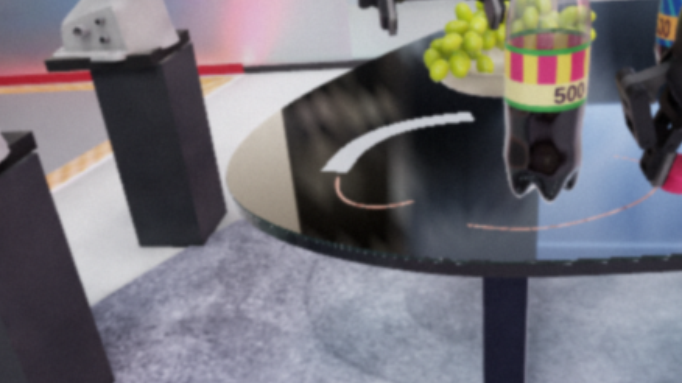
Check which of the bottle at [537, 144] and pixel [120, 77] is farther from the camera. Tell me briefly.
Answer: That's pixel [120, 77].
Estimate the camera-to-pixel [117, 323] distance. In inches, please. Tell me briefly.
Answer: Estimated at 41.4 inches.
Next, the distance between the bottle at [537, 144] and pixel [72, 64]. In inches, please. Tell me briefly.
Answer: It's about 34.4 inches.
